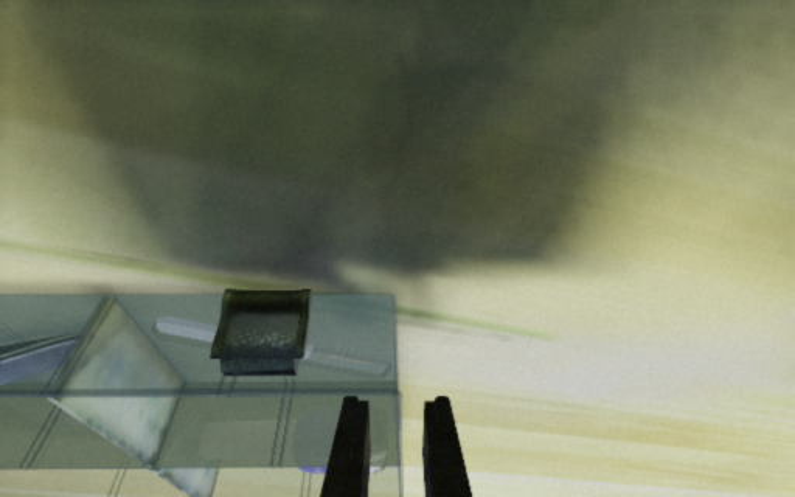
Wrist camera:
Q1. Is point <716, 424> less than 40 cm from where the fingers end?
[a] Yes [b] No
A1. a

Q2. Is point <79, 98> less than 26 cm from where the fingers end?
[a] No [b] Yes
A2. b

Q3. Is point <739, 166> less than 6 cm from where the fingers end?
[a] Yes [b] No
A3. b

